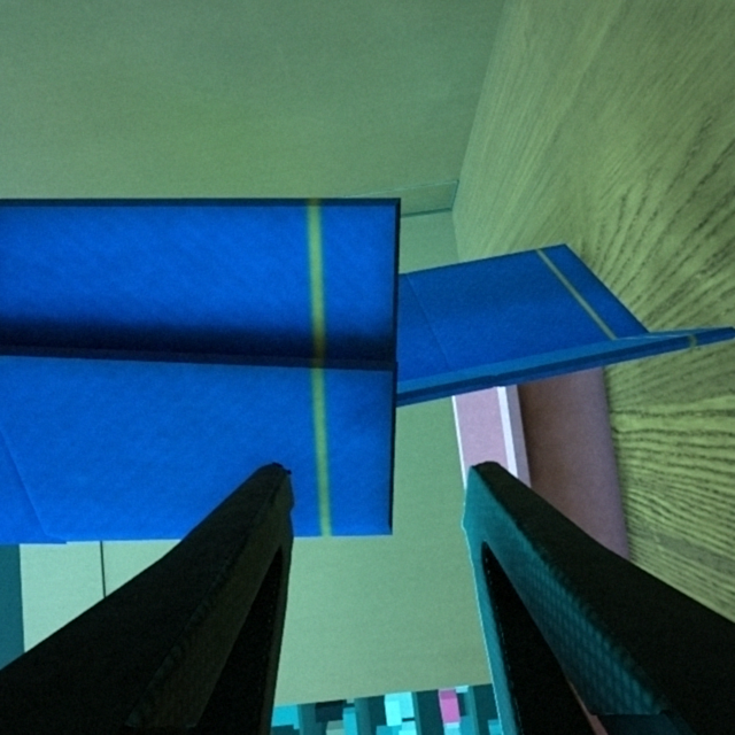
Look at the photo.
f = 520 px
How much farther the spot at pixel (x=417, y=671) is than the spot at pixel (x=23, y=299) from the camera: 706 millimetres.
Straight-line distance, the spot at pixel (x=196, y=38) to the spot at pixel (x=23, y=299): 462 millimetres.
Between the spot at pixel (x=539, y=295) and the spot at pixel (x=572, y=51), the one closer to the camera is the spot at pixel (x=539, y=295).
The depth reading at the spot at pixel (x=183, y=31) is 452 millimetres.
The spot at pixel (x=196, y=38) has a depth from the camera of 461 millimetres.
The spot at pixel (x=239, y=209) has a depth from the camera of 95 millimetres.
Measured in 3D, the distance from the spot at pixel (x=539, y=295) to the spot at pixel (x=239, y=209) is 168 millimetres.
